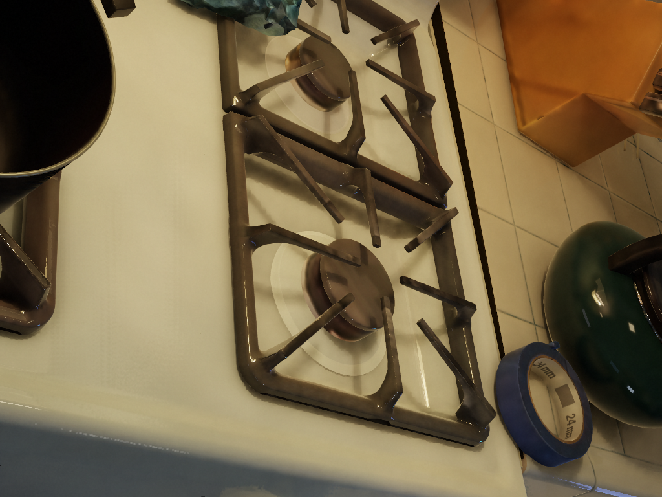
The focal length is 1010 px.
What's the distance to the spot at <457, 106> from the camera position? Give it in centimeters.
105.0
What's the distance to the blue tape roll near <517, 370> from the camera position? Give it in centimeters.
87.1
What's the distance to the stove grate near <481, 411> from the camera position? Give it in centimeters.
82.2
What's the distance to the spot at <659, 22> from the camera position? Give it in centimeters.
102.3
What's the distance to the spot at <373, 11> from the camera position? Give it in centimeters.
102.4
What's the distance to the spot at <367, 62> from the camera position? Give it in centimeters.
93.1
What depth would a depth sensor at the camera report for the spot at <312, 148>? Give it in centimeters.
84.8
